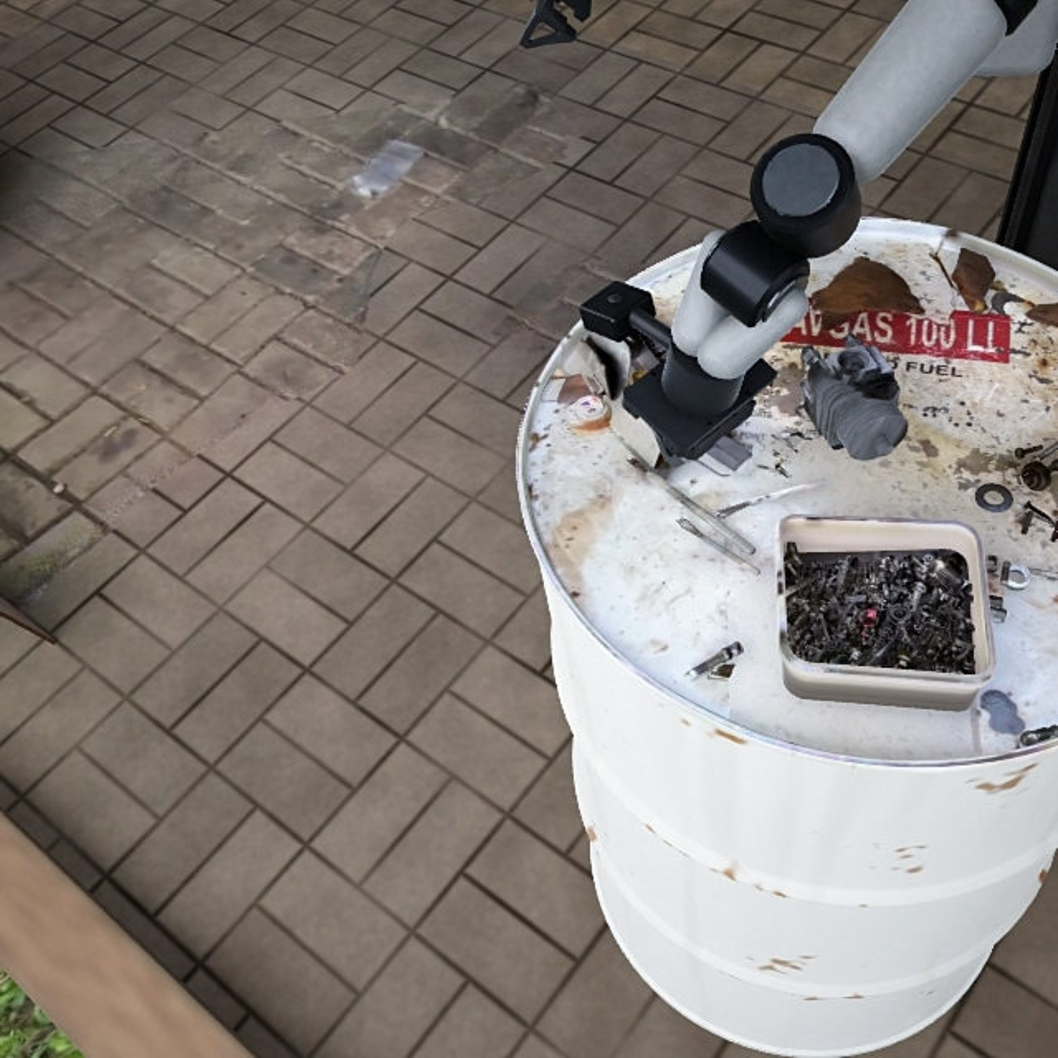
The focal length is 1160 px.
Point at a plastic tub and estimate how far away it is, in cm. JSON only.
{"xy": [834, 529], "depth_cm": 89.6}
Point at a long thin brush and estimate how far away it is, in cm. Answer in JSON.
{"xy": [743, 546], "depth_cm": 94.3}
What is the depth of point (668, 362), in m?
0.823
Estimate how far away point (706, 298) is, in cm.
78.4
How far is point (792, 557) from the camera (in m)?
0.898
